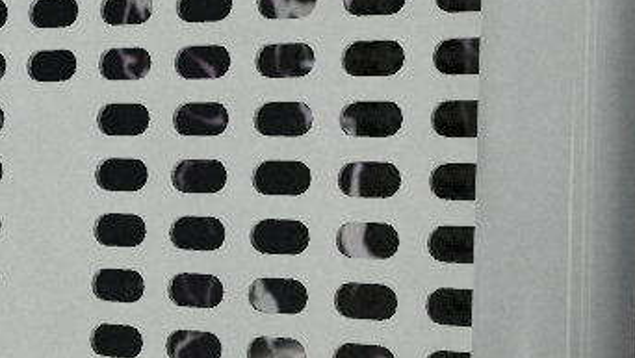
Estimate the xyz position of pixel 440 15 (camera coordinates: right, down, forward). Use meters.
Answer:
(0.019, -0.025, 0.217)

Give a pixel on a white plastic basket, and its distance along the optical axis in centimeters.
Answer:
[535, 190], 10.7 centimeters

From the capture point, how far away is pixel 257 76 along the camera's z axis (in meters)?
0.23

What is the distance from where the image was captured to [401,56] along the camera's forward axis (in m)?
0.34

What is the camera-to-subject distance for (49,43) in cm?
25.4

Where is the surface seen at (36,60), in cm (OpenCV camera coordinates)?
(-7.8, -3.3, 40.3)

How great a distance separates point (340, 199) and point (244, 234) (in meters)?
0.02

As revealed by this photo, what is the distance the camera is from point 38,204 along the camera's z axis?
254mm

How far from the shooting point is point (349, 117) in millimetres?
349

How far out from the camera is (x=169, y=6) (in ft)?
0.79

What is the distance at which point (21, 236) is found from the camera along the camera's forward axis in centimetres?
25.6

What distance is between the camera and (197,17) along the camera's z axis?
373 mm

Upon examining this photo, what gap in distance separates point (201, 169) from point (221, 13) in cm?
4.1
